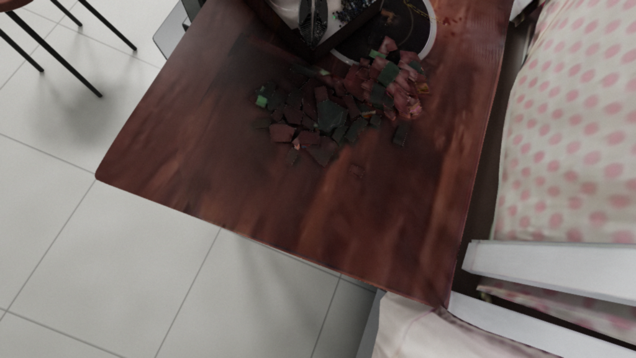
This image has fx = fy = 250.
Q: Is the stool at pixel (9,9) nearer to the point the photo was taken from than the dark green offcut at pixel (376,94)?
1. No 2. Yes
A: 1. No
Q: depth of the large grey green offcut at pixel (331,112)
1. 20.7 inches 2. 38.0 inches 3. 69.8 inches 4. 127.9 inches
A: 1. 20.7 inches
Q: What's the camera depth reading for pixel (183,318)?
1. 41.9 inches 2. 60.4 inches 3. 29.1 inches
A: 1. 41.9 inches
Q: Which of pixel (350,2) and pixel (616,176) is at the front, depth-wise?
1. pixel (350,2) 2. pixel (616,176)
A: 2. pixel (616,176)
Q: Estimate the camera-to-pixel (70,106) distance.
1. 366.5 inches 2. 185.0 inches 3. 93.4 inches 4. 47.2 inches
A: 4. 47.2 inches
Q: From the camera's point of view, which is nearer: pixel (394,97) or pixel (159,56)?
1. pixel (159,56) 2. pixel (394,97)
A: 2. pixel (394,97)
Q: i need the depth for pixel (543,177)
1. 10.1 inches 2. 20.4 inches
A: 2. 20.4 inches
